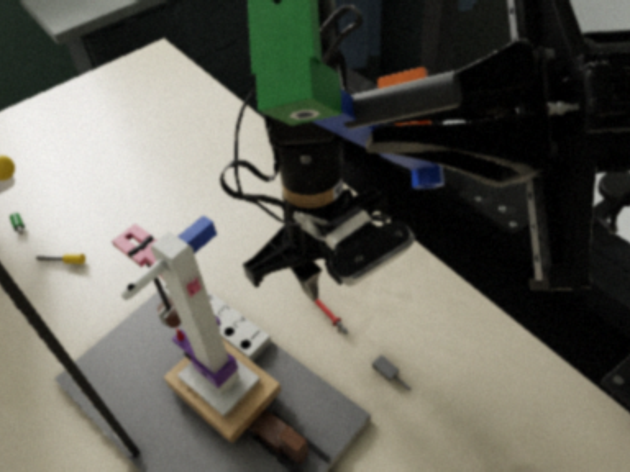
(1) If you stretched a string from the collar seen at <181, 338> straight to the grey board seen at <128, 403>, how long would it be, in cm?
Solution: 10.0
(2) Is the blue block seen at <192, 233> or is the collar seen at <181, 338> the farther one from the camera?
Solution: collar
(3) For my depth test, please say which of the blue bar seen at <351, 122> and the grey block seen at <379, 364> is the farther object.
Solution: grey block
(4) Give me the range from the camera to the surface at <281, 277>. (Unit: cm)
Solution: 72.1
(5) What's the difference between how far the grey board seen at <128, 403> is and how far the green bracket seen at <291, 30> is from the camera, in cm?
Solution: 39.9
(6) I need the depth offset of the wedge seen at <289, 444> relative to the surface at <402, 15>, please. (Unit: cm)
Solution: -151.0
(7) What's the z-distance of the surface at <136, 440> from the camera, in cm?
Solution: 57.9
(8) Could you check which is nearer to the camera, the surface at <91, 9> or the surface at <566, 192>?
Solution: surface at <566, 192>
